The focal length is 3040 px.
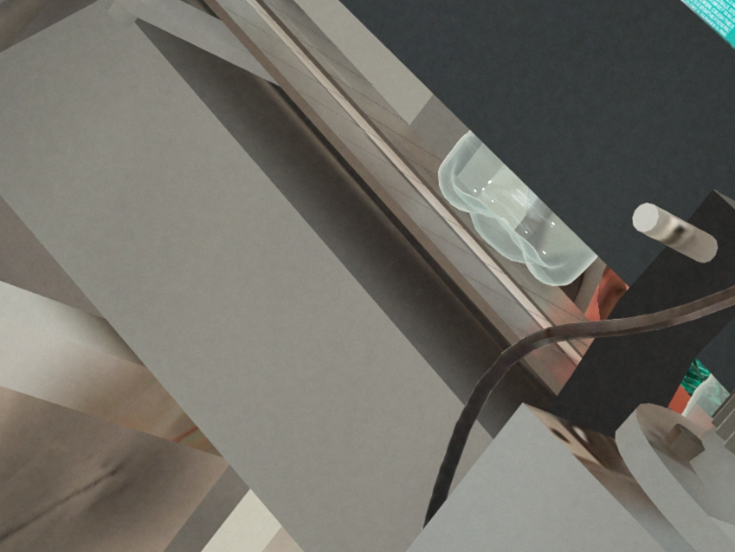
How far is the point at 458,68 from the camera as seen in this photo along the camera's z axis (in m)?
1.569

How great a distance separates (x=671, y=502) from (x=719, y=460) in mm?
40

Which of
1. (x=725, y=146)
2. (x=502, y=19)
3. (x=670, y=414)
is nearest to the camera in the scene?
(x=670, y=414)

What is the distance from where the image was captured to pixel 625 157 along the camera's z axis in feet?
4.908

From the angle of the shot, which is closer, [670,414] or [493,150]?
[670,414]

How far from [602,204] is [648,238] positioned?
34 mm

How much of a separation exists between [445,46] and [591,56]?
0.090 metres

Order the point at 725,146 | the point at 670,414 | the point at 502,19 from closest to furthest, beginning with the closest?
the point at 670,414, the point at 725,146, the point at 502,19

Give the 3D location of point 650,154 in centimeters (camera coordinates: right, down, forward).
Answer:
(13.9, -5.9, 148.8)

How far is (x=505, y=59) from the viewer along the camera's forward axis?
155.5cm

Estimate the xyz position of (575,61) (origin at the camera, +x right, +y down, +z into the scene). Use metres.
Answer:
(0.105, -0.108, 1.530)

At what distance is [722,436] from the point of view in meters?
1.144

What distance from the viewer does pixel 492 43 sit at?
156.2cm

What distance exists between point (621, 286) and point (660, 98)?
17.8 cm

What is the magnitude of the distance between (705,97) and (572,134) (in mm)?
74

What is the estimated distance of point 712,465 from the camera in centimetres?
113.6

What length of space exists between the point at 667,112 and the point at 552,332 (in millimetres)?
308

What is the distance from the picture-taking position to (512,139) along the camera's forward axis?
60.52 inches

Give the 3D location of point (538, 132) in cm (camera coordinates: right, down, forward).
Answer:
(8.6, -7.2, 152.9)

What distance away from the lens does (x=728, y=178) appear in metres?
1.459

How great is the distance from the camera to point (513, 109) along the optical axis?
154.2 cm

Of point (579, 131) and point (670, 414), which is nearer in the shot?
point (670, 414)
